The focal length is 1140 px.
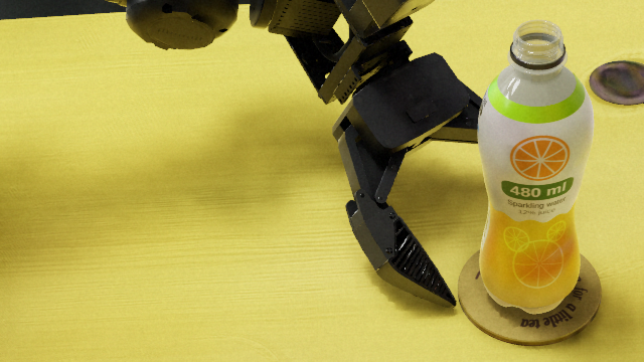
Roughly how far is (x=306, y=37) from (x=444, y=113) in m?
0.129

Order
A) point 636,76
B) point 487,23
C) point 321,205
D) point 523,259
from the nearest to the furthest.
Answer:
point 523,259
point 321,205
point 636,76
point 487,23

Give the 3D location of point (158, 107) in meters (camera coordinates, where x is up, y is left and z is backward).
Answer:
(0.062, 0.137, -0.959)

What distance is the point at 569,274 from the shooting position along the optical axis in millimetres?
723

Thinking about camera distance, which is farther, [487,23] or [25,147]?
[487,23]

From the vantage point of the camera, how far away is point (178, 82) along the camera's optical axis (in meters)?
0.981

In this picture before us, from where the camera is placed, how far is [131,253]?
83.3 centimetres

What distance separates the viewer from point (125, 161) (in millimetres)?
911

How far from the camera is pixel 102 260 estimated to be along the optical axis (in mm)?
831

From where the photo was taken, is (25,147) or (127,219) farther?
(25,147)

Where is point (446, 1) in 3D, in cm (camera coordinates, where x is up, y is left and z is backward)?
(16.2, -11.2, -103.2)

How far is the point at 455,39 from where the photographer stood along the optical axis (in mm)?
988

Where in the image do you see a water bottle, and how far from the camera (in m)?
[515, 122], 0.639 m

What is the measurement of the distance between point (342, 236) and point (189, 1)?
203 millimetres

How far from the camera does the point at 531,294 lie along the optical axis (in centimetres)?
72.2

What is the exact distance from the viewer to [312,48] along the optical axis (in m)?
0.843

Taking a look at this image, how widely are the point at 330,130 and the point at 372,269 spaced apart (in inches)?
6.22

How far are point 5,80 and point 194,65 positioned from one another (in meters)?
0.169
